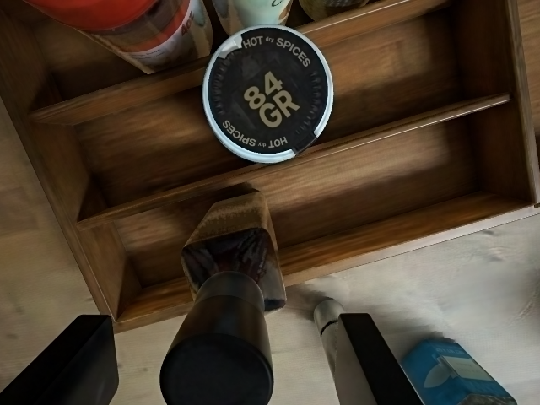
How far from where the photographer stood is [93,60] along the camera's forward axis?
0.193 metres

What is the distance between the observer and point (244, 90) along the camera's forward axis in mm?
120

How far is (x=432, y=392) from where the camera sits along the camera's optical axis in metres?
0.217

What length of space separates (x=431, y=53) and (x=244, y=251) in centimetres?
18.2

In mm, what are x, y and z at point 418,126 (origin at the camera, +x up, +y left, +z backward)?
(42, -81, -171)

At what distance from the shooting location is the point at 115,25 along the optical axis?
0.329ft

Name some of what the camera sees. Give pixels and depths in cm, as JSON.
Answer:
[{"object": "dark bottle", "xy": [245, 263], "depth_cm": 11.3}]

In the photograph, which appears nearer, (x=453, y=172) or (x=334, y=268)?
(x=334, y=268)

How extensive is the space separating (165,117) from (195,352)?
168 millimetres

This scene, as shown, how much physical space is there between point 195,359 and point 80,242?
0.453 feet

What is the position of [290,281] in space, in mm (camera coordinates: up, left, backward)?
(-47, -12, -182)

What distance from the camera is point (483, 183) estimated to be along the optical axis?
0.216 meters

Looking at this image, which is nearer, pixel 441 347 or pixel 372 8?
pixel 372 8

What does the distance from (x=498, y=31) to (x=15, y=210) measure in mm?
326

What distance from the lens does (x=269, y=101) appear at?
0.398ft

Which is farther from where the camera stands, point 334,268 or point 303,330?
point 303,330

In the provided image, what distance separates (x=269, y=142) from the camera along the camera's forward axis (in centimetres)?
12.4

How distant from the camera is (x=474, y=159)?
216mm
